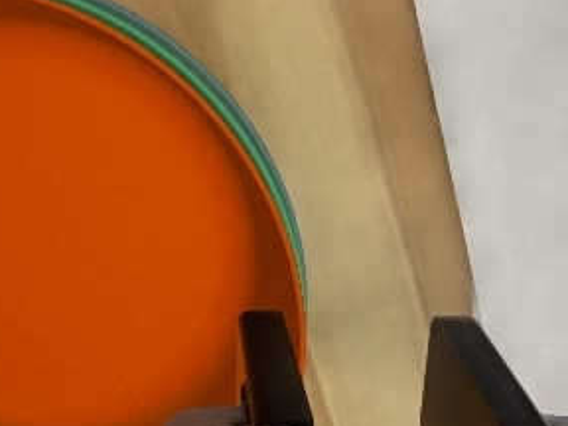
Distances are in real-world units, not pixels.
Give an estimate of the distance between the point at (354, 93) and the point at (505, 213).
1.6 in
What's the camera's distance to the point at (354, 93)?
8.9 in
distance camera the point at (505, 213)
9.0 in
